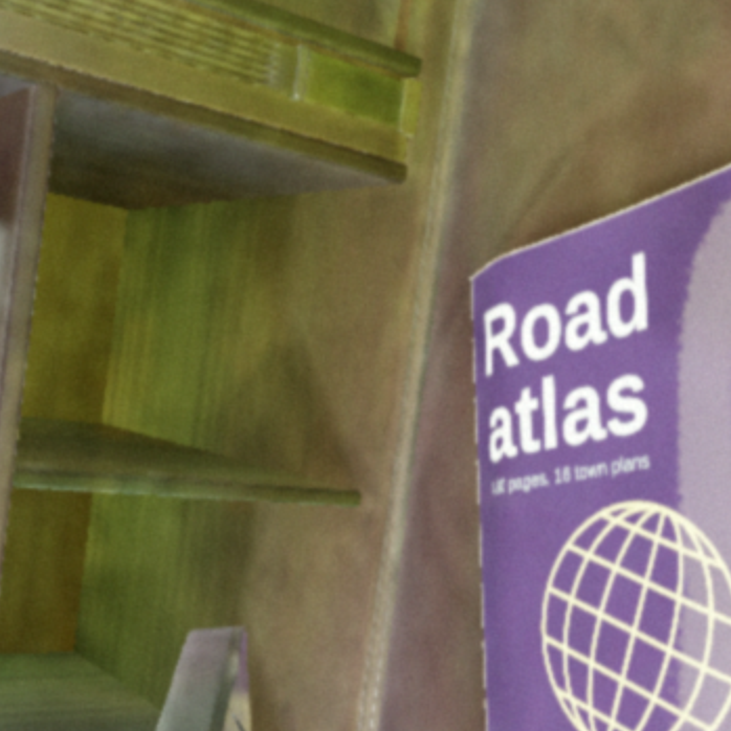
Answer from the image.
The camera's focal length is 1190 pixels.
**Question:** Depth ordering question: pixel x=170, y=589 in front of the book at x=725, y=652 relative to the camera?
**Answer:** no

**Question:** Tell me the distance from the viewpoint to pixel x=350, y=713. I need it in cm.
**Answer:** 41.9cm

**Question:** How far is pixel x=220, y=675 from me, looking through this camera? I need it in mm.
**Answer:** 137mm

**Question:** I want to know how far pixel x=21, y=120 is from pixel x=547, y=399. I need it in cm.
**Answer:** 17.6cm

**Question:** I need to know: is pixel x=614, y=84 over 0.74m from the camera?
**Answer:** no

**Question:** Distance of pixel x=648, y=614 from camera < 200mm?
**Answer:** no

